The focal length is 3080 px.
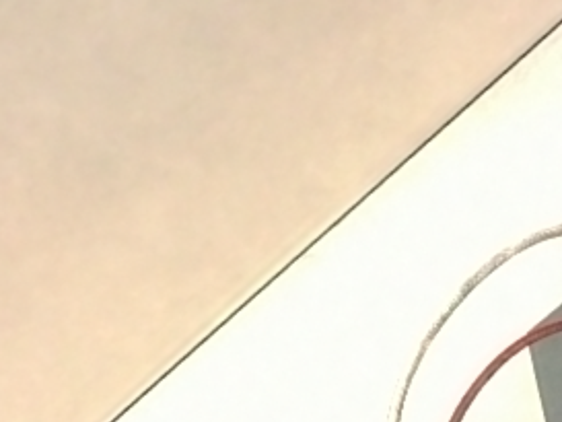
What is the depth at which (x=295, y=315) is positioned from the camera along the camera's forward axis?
98.8cm

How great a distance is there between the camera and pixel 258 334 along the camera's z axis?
99.4cm

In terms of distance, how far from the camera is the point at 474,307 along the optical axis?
942mm

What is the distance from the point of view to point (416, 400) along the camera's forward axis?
36.76 inches

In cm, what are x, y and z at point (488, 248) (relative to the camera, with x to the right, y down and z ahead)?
(6.4, 1.1, 95.4)

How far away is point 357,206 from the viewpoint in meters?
1.001

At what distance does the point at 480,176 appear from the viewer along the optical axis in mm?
975

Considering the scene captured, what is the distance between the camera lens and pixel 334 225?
1.002m

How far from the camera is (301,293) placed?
0.993 m

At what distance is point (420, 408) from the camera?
3.053 feet
